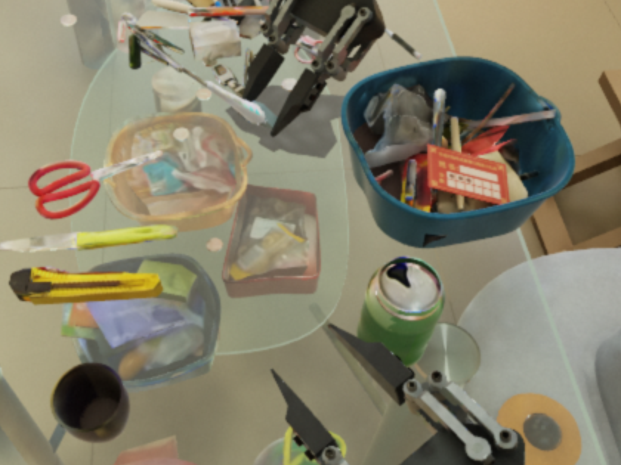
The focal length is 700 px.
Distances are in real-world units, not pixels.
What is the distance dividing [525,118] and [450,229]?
15.6cm

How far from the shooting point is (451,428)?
334 mm

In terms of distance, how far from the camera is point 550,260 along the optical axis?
987 mm

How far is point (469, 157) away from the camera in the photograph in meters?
0.74

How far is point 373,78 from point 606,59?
103.3 centimetres

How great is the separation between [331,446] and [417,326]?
0.25 m

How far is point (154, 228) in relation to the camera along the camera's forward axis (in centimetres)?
73.4

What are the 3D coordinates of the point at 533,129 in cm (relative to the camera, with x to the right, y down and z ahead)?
(23.9, -11.2, 77.6)

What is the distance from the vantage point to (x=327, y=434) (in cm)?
35.4

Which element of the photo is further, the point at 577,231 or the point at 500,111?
the point at 577,231

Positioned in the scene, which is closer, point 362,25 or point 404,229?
point 362,25

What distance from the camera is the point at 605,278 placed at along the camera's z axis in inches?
37.71

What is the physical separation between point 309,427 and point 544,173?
19.77 inches

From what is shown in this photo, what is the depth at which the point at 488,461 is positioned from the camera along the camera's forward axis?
1.055ft

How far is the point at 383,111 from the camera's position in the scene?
29.91 inches

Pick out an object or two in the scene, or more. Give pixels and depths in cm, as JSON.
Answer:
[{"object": "green beer can", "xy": [395, 303], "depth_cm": 58.3}, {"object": "yellow utility knife", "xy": [80, 284], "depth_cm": 68.3}, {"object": "dark cup", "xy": [92, 409], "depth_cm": 62.1}, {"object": "red printed card", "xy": [442, 174], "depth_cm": 71.7}]

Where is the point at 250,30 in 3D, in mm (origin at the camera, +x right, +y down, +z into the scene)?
(-80, -270, 928)

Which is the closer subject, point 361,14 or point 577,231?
point 361,14
